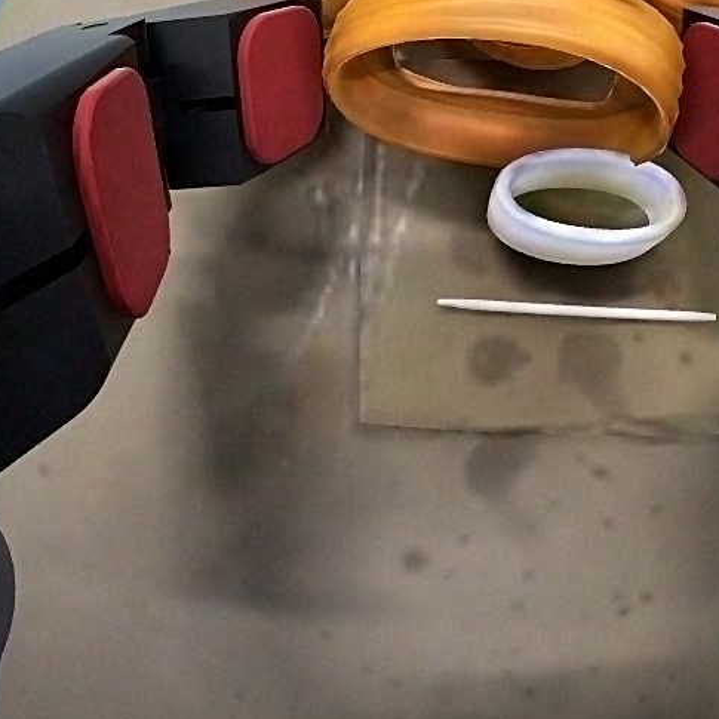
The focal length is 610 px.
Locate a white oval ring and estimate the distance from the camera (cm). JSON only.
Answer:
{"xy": [596, 223], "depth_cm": 16.1}

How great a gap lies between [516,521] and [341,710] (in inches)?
3.11

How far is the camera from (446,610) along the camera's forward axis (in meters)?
0.165

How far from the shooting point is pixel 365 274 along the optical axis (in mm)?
173

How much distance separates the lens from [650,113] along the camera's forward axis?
133 millimetres

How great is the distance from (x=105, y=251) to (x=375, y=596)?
12.7cm

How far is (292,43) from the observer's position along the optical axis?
125 millimetres

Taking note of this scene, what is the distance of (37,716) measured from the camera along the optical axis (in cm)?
17.6

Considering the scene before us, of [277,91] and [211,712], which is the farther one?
[211,712]

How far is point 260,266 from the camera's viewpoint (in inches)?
7.03

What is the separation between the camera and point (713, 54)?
103 mm

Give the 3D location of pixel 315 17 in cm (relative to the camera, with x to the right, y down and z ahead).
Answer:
(-1.4, -8.2, 13.2)

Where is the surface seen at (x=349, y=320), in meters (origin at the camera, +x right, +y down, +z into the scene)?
(-0.003, -0.011, 0.174)

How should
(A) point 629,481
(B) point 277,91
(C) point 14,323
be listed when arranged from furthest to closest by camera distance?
(A) point 629,481 → (B) point 277,91 → (C) point 14,323

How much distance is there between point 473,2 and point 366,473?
0.404ft

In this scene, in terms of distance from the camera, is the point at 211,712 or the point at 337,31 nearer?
the point at 337,31

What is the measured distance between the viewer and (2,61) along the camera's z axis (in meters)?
0.080

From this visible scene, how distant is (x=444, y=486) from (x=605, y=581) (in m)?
0.055
